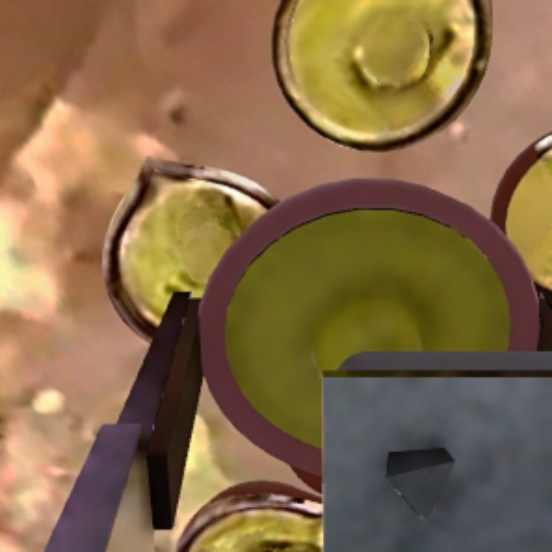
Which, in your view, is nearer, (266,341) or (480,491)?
(480,491)

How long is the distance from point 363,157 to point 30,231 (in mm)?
127

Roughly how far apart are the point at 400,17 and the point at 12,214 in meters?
0.156

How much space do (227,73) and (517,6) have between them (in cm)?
10.5

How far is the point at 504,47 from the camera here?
0.235m

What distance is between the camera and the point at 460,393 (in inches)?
1.67

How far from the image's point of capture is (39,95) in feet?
0.776

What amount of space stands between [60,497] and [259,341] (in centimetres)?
20.3

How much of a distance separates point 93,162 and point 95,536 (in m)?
0.182

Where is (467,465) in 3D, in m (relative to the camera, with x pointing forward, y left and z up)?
(0.043, -0.011, -0.011)

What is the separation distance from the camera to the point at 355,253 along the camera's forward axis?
5.31 inches

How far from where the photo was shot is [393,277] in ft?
0.451

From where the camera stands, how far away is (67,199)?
10.00 inches

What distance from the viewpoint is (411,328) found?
13.6 centimetres

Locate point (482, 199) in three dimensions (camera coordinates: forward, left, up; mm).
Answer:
(259, -79, 29)

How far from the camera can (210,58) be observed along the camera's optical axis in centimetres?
23.3

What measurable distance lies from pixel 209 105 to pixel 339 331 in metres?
0.133

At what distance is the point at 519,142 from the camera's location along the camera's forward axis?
250 millimetres

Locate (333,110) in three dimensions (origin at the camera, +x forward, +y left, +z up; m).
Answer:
(0.217, -0.019, 0.054)

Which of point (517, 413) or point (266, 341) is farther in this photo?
point (266, 341)
